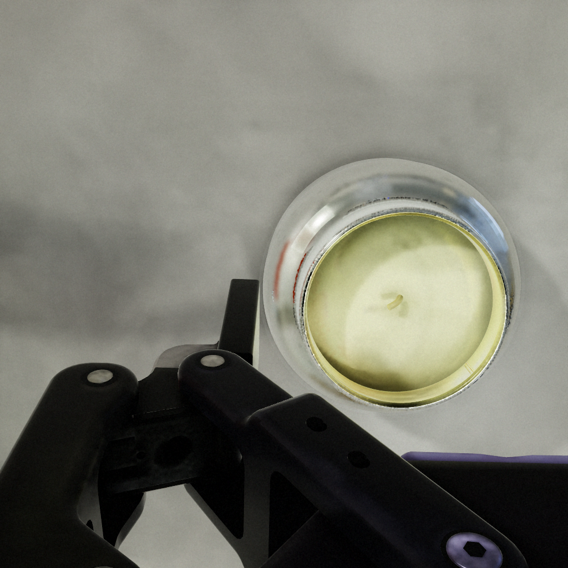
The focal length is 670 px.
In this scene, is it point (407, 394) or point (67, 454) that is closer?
point (67, 454)

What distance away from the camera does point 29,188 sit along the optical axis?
240 mm

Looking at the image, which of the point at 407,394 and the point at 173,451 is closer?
the point at 173,451

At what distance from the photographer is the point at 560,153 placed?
0.767 ft

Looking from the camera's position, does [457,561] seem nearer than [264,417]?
Yes

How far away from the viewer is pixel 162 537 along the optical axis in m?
0.269

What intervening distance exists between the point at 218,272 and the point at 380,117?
0.262ft

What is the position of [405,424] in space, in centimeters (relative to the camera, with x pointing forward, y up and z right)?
(25.6, -5.4, 4.7)

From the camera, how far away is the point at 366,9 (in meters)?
0.225

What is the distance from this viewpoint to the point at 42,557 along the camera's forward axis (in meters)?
0.075

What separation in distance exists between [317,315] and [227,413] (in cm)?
10.0

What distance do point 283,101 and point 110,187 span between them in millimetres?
69

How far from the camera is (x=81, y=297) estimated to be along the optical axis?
9.78 inches

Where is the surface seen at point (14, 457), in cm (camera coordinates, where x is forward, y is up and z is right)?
(9.1, -2.4, -3.7)

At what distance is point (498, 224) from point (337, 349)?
0.061 meters

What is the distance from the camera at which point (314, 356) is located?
0.616ft

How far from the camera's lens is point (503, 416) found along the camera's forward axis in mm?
255
